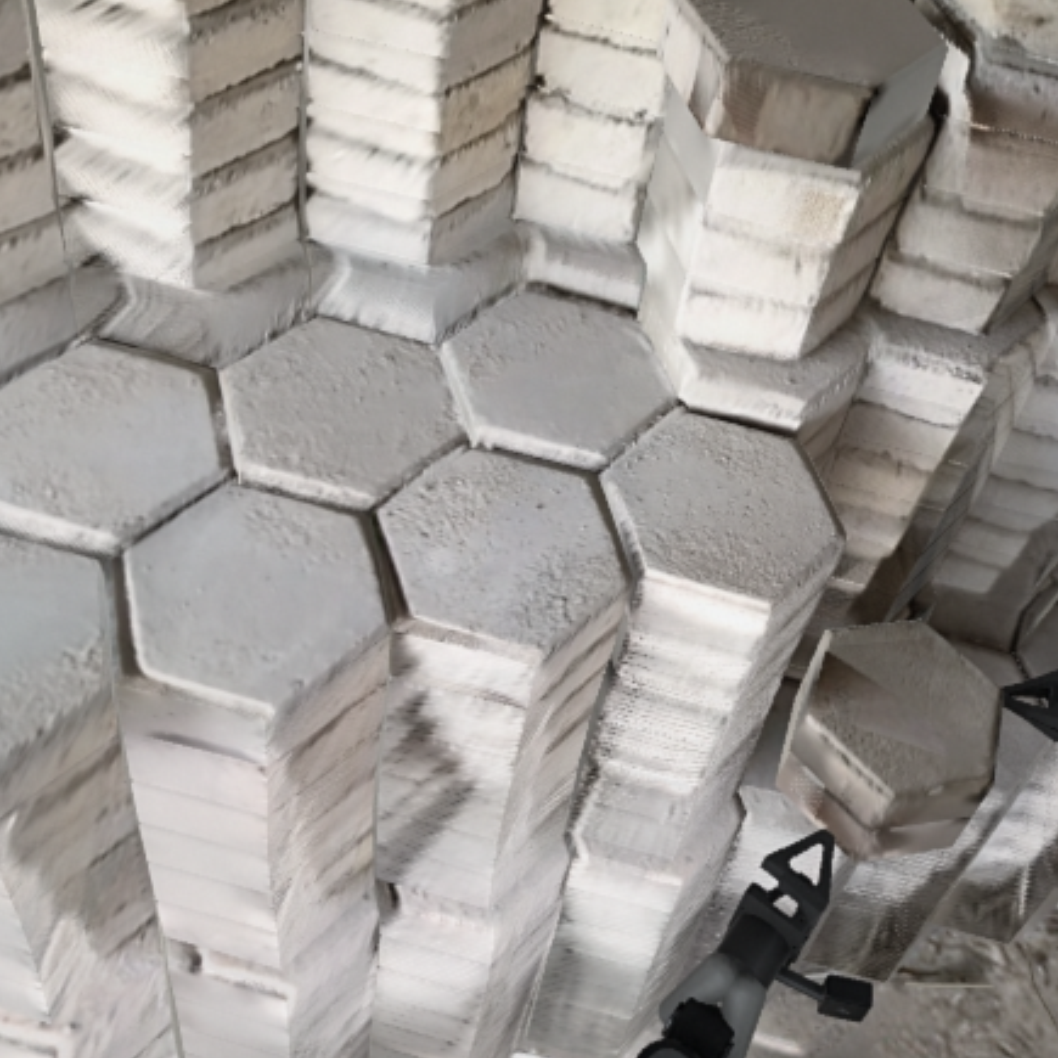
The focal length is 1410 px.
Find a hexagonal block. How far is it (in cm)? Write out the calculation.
Location: (867, 745)
Endpoints: (884, 828), (909, 620)
Size in pixels = sqrt((909 - 884)^2 + (828 - 620)^2) = 209 px
True size ≈ 22.2 cm
Depth = focal length * true size / size in pixels = 1410 * 22.2 / 209 = 149.8 cm
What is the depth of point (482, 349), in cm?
128.0
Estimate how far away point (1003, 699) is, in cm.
147.8
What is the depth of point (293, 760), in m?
1.092
